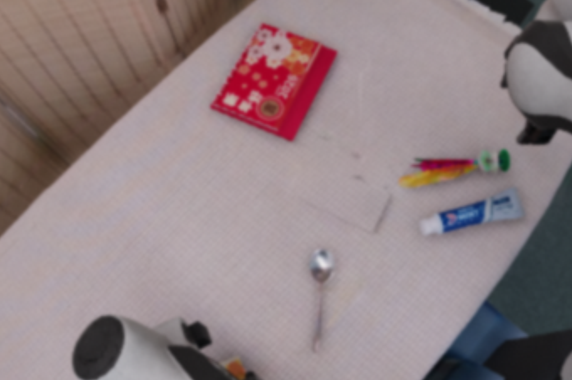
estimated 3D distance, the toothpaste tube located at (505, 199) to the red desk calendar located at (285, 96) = 44 centimeters
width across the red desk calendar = 17 centimeters
